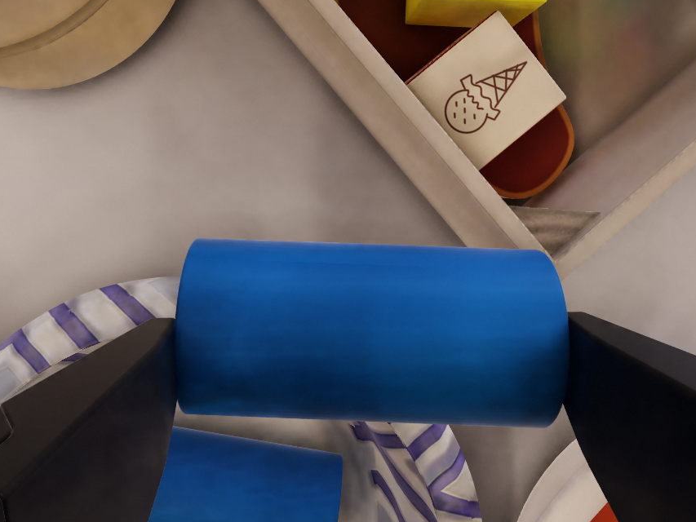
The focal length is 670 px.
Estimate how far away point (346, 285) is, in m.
0.10
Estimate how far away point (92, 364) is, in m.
0.08
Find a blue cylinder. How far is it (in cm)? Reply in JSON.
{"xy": [259, 356], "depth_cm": 9.9}
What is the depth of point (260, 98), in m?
0.20
